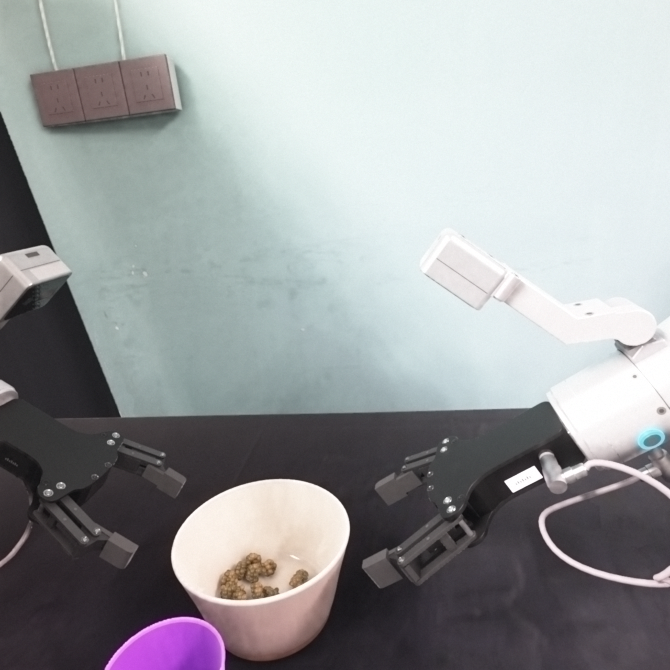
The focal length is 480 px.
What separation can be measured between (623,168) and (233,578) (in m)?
0.851

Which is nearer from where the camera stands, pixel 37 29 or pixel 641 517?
pixel 641 517

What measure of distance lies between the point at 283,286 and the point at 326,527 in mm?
619

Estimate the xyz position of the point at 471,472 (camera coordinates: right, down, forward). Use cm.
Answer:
(8.6, 8.7, 30.4)

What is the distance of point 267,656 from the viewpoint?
33.6cm

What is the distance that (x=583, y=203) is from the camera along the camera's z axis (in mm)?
834

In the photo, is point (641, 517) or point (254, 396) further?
point (254, 396)

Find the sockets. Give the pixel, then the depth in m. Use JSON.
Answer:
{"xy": [112, 96], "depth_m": 0.839}

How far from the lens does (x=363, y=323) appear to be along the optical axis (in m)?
0.959

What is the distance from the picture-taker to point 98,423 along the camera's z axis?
725 mm

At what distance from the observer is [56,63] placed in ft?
2.806

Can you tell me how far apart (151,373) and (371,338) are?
1.555 ft

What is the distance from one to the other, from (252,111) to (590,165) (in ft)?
1.949

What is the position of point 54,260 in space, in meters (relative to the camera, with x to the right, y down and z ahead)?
(-0.191, -0.051, 0.327)

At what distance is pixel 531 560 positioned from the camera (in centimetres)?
40.9

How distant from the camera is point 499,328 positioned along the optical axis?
92.3 cm

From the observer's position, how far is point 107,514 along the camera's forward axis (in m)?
0.512

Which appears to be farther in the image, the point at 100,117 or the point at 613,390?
the point at 100,117
